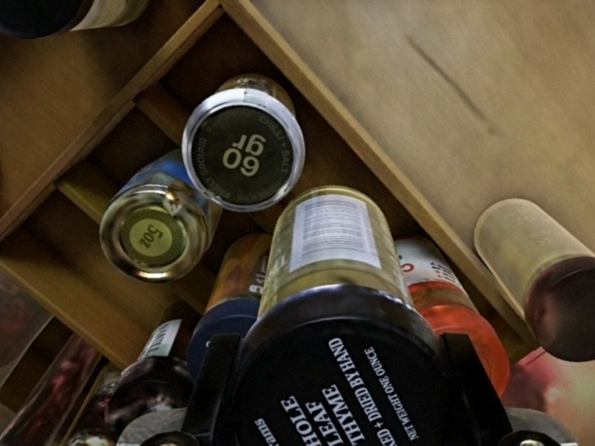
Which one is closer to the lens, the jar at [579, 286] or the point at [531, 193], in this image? jar at [579, 286]
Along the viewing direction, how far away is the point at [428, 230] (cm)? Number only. 30.7
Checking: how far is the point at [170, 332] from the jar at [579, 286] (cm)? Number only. 21.8
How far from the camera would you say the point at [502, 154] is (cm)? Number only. 34.5
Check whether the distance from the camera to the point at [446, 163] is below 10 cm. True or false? false
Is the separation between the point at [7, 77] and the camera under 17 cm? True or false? false
